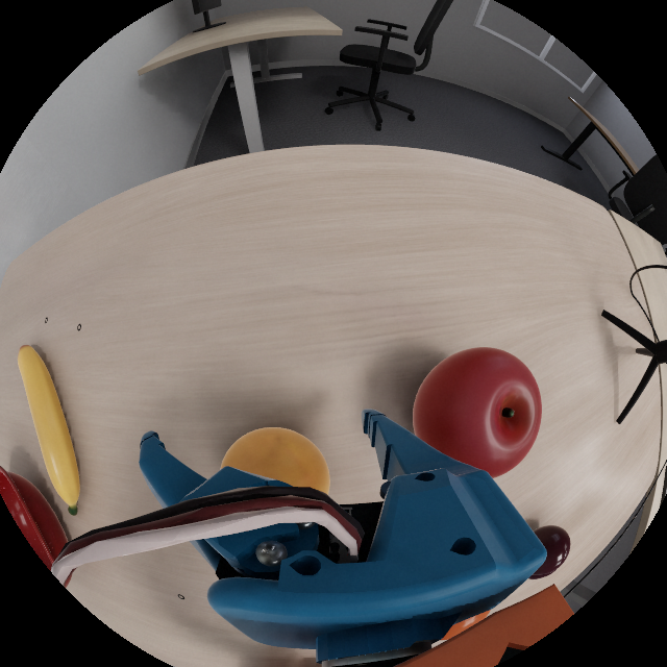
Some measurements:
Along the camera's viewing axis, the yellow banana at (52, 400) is twelve centimetres out.
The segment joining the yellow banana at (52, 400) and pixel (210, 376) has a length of eighteen centimetres.
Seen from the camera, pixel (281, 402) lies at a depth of sixteen centimetres.
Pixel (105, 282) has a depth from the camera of seventeen centimetres.
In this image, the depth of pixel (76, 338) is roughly fifteen centimetres.
